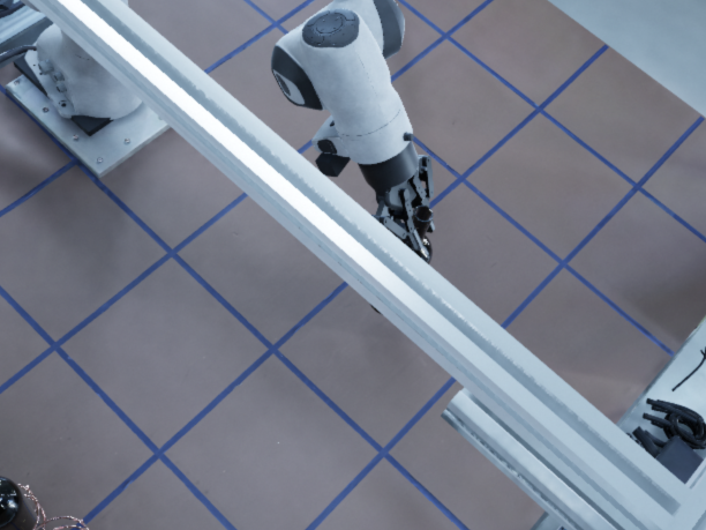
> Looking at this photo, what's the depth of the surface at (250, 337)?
The range from the camera to the surface at (250, 337) is 5 feet.
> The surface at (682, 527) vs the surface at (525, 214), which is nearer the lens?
Out of the surface at (682, 527) and the surface at (525, 214), closest to the camera is the surface at (682, 527).
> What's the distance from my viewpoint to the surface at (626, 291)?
The range from the camera to the surface at (626, 291) is 5 feet.
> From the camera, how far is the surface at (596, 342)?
Measured from the camera, the surface at (596, 342) is 5 feet away.
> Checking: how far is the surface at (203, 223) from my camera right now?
Relative to the camera, the surface at (203, 223) sits at a depth of 5 feet.
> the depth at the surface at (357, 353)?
The surface at (357, 353) appears at a camera distance of 5 feet.
